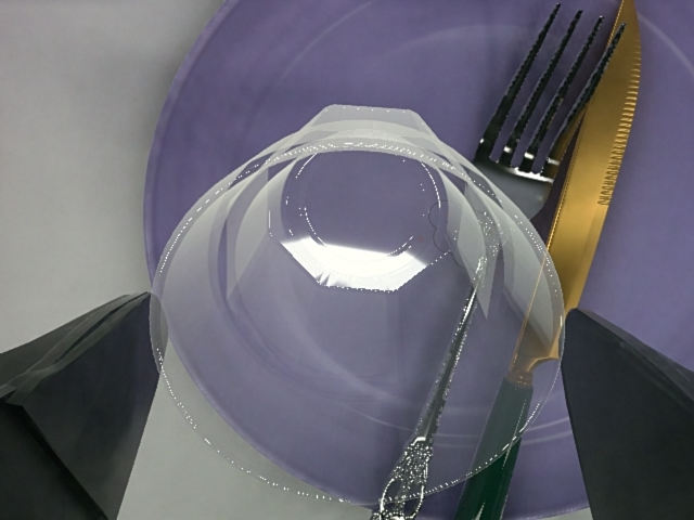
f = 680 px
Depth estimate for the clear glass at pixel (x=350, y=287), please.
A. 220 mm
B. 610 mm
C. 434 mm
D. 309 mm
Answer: A
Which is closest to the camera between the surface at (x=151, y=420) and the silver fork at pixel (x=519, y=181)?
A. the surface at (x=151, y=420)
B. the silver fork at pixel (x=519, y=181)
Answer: B
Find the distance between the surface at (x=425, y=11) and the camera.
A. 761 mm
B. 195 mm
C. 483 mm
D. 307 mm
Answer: B
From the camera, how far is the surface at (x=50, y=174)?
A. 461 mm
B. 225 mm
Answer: B
